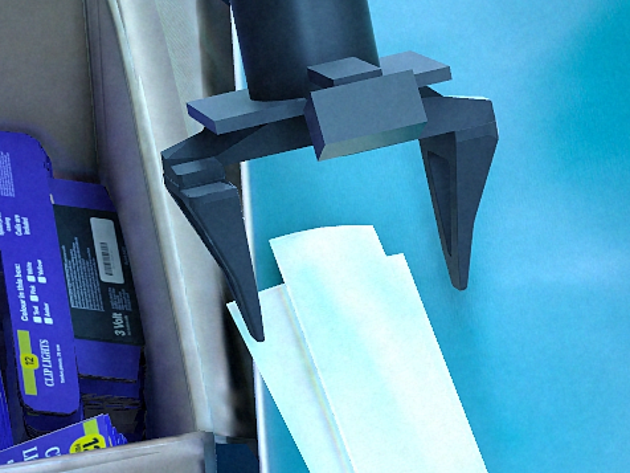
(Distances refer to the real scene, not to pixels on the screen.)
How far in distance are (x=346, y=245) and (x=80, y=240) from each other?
37.7cm

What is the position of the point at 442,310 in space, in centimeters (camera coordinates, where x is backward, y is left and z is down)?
(-132.1, -5.6, 3.3)

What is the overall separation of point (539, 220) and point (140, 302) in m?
0.35

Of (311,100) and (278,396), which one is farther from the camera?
(278,396)

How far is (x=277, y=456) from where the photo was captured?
1.26 metres

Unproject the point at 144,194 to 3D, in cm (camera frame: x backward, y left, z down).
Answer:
(-152.4, 8.6, -2.1)

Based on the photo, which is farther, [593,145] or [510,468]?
[593,145]

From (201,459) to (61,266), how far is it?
319mm

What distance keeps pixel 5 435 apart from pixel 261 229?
248 millimetres

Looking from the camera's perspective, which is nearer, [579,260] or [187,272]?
[579,260]

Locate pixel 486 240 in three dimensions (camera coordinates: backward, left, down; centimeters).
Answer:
(-135.3, -7.7, 0.2)

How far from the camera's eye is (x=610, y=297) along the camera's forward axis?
1.32 metres

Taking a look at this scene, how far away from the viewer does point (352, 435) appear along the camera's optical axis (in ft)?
4.13

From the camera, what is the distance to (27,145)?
1.73 m

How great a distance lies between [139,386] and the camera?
5.437ft

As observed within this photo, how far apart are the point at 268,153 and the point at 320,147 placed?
4.27 inches

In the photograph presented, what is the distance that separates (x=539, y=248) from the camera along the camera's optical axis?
1348mm

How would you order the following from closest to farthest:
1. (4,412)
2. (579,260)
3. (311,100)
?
(311,100), (579,260), (4,412)

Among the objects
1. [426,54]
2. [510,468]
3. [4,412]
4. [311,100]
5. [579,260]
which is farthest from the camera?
[4,412]

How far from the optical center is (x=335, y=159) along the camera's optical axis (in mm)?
1395

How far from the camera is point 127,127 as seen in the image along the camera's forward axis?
1.59m

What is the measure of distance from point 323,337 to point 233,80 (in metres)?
0.38

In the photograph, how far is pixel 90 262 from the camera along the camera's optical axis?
168.1 cm
